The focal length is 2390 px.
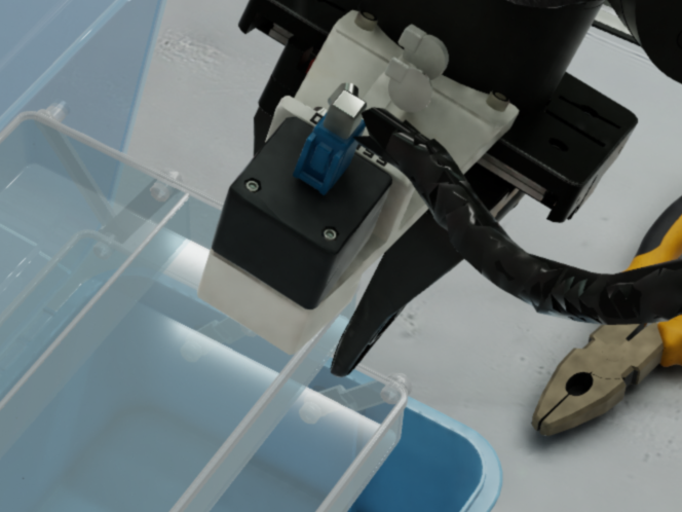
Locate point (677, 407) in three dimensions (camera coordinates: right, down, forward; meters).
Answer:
(0.121, 0.055, 0.857)

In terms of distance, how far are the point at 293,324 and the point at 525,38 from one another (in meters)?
0.100

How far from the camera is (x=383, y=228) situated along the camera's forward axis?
0.578 meters

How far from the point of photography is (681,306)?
0.464 m

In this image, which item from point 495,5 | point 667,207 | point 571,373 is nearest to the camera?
point 495,5

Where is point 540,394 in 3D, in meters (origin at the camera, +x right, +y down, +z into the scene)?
(0.072, 0.050, 0.859)

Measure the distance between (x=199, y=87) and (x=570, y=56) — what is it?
0.344 m

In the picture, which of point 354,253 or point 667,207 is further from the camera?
point 667,207

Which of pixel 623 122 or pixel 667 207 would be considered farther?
pixel 667 207

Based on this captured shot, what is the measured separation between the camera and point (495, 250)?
49.6 centimetres

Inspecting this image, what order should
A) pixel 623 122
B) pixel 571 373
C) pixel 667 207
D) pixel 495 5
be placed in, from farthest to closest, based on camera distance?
pixel 667 207 → pixel 571 373 → pixel 623 122 → pixel 495 5

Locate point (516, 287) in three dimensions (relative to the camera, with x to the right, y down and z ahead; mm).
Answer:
(36, 6, 487)

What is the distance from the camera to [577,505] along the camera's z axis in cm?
82.8

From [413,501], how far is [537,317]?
11.5 centimetres

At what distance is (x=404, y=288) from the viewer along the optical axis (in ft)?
2.112

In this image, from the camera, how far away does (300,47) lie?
2.041 feet

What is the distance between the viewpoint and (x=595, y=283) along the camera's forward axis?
1.558 ft

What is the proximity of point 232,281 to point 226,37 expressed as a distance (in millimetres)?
410

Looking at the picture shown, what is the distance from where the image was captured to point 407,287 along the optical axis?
25.31 inches

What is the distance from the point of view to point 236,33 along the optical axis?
97.1cm

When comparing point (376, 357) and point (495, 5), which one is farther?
point (376, 357)

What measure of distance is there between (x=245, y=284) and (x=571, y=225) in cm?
36.0

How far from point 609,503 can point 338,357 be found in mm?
189
